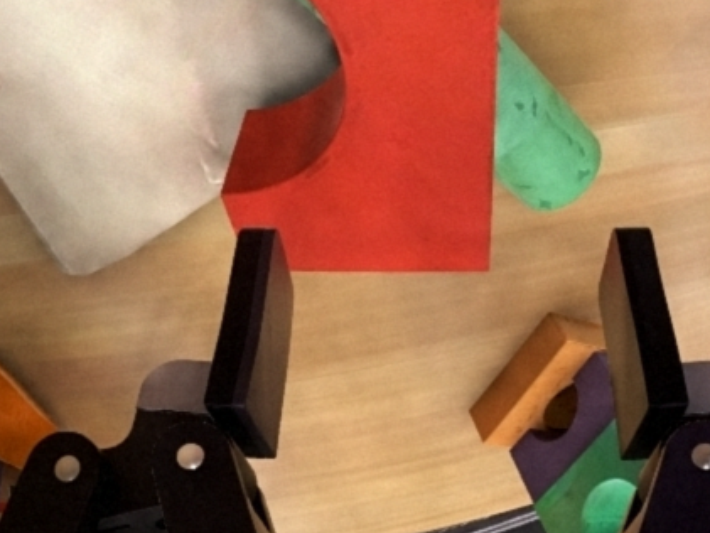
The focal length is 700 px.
> Where along the depth axis is the light orange block at [543, 349], counting from the camera (centimetres)? Answer in JSON.
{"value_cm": 32.1}
> Let me know the depth of the spot at [125, 501]. Use centimetres. Answer in JSON.
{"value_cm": 9.6}
> what is distance of the spot at [287, 491] to the camera
Use centimetres. Answer in JSON.
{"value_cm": 37.8}
> From the camera, how far is the purple block at [545, 454] (centimetres)? Answer in JSON.
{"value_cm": 32.7}
> What's the camera's distance to the spot at [464, 309] (centimetres)? Answer in JSON.
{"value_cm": 31.2}
